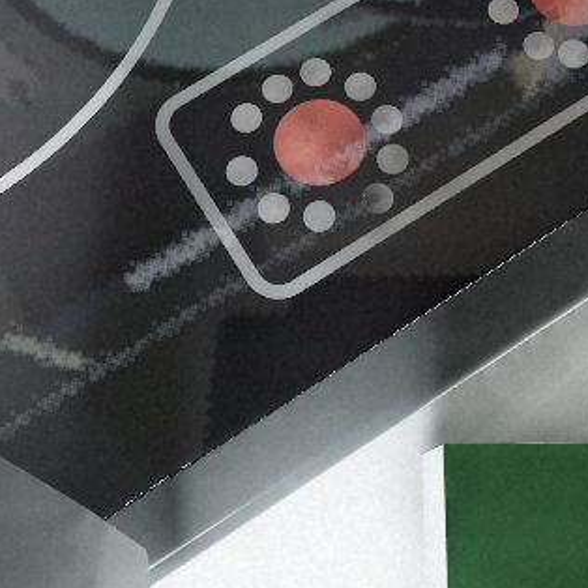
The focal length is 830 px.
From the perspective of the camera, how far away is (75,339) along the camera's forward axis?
0.096m

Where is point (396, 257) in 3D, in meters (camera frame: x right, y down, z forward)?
(0.012, -0.004, 0.094)

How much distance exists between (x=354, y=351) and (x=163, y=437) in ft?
0.075

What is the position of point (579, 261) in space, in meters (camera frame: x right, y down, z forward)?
(0.032, -0.004, 0.091)

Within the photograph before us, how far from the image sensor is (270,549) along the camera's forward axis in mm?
93

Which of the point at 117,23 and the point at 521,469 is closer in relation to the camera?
the point at 521,469

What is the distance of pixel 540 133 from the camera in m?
0.095

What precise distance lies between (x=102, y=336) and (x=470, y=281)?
0.042 m

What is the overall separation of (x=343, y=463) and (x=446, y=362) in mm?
16

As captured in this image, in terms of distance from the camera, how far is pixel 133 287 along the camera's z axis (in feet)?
0.317

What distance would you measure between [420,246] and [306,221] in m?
0.013

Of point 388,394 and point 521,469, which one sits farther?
point 388,394

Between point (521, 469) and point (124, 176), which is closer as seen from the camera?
point (521, 469)

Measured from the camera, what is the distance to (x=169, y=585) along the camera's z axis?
93mm

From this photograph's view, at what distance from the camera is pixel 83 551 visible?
57 millimetres

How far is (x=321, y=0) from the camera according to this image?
0.102 m

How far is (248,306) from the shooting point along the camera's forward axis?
95 mm

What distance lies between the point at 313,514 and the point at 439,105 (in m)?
0.049

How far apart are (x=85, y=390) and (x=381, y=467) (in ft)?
0.111

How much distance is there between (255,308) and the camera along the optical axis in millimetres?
94

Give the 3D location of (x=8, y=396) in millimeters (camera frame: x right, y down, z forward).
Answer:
(-31, 11, 95)
